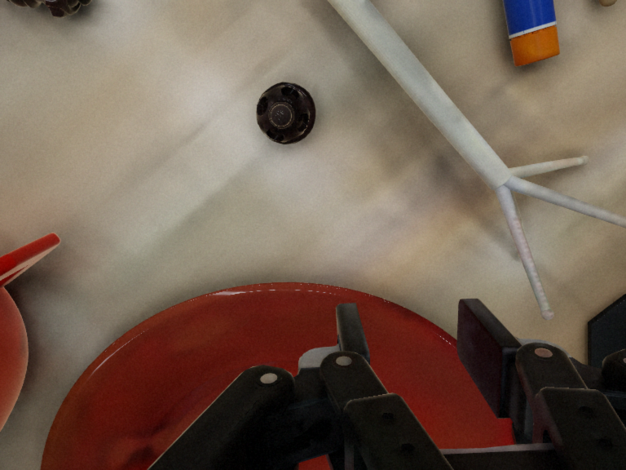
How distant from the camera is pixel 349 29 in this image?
0.227 meters

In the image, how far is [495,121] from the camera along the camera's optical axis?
0.239m

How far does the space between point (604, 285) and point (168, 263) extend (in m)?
0.233

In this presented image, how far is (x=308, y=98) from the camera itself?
0.227m

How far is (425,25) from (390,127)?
4.9 centimetres

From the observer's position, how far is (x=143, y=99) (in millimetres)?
232

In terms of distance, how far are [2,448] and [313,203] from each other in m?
0.225

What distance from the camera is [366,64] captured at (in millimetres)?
231

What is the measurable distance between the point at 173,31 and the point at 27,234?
0.125m

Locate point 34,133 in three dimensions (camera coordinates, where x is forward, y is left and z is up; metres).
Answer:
(0.234, 0.134, 0.049)

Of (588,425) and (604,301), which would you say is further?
(604,301)

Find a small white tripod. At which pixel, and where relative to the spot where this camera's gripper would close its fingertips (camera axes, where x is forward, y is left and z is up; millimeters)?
[482,152], offset (40, -40, 65)

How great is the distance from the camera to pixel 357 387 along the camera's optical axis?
0.108 meters

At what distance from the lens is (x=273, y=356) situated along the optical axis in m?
0.254

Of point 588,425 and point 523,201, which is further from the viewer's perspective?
point 523,201

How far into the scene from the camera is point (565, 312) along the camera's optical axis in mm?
266

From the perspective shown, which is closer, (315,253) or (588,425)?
(588,425)

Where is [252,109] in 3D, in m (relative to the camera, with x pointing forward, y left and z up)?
(0.234, 0.029, 0.060)

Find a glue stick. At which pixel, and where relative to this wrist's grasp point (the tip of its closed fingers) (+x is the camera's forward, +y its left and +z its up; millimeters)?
[529, 44], offset (47, -63, 114)
